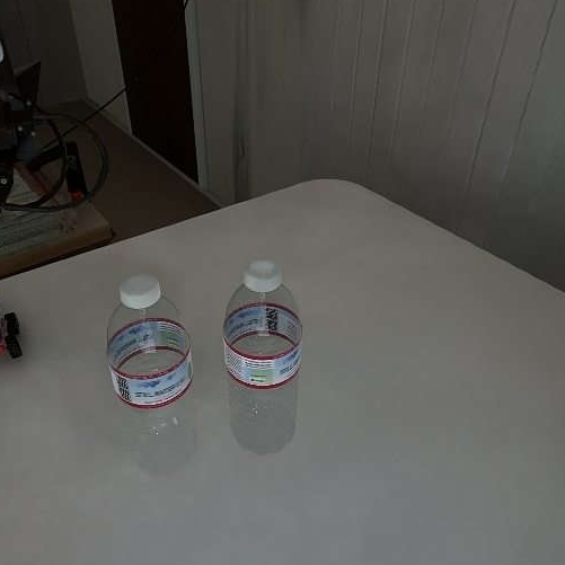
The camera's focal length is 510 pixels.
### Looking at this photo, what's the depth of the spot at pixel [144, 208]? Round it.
235 centimeters.

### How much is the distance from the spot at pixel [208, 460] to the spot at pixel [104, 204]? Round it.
212 centimeters.

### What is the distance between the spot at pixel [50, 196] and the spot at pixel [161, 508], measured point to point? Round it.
28 centimeters.

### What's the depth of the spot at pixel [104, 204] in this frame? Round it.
237 centimeters.

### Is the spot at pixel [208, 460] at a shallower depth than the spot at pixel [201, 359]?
Yes.

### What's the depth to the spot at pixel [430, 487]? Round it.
46 centimeters.

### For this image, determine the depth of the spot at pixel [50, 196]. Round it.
40 centimeters.

